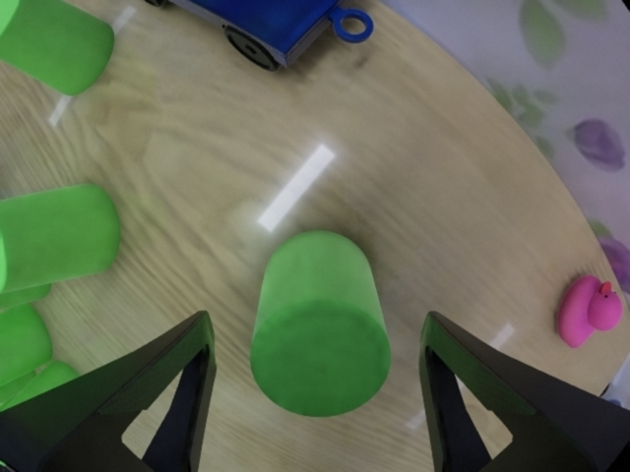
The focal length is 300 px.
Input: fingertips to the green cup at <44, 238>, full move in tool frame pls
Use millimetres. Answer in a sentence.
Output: That's 130 millimeters left, 25 millimeters up and 19 millimeters forward.
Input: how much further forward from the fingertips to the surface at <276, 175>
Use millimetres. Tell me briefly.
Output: Close to 84 millimeters.
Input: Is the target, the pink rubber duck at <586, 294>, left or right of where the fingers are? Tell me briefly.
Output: Should be right.
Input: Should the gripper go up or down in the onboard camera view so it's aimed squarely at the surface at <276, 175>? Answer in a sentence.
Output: The answer is up.
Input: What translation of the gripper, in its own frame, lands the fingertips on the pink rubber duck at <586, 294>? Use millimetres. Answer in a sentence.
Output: The hand-frame displacement from the fingertips to the pink rubber duck at <586, 294> is 189 millimeters right, 30 millimeters down and 39 millimeters forward.
